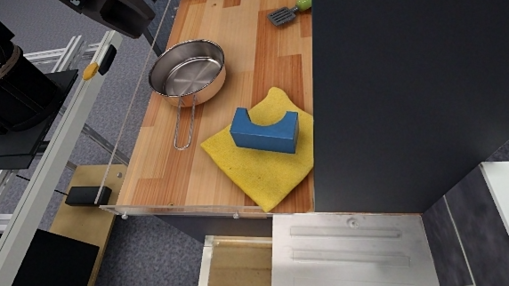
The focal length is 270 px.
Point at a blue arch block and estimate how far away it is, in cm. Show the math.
Location: (275, 139)
Opposite edges: (231, 125), (298, 133)
Span in pixels = sqrt((298 - 231)^2 + (133 - 125)^2) = 67 px
Actual span: about 6.5 cm
Distance = focal length * actual span / span in pixels = 270 * 6.5 / 67 = 26.2 cm
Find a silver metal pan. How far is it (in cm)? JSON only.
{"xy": [181, 70], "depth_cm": 37.8}
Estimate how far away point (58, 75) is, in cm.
42.9
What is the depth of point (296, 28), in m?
0.376
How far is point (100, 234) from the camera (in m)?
0.841
